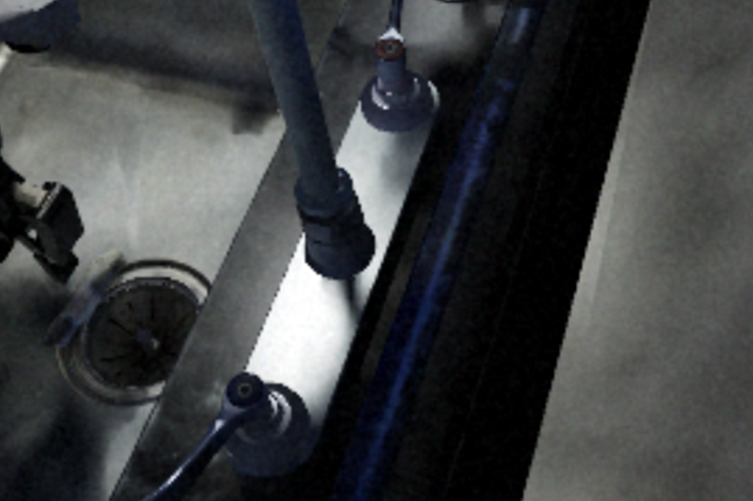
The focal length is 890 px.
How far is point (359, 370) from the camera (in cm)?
45.1
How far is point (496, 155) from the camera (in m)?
0.387
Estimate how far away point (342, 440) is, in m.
0.434
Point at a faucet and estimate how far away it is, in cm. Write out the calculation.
Pixel: (334, 281)
Endpoints: (288, 265), (386, 300)
Span in pixels = √((386 - 288)² + (300 - 265)²) = 104 px
True span ≈ 5.4 cm
Distance = focal length · true span / span in pixels = 890 · 5.4 / 104 = 46.2 cm
